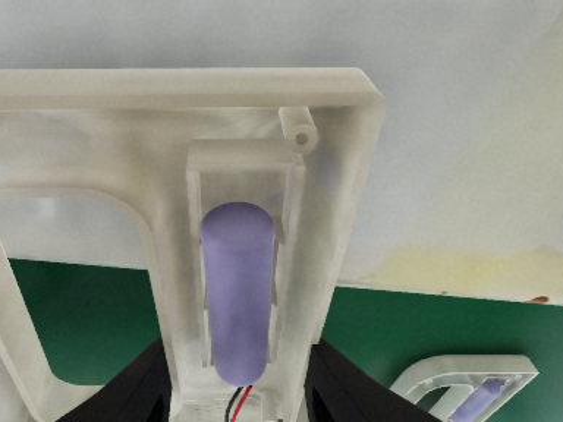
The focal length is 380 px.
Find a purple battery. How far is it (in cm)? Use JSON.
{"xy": [227, 249], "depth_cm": 6.8}
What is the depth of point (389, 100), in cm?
9.9
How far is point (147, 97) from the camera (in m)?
0.053
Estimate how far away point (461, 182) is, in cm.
12.0
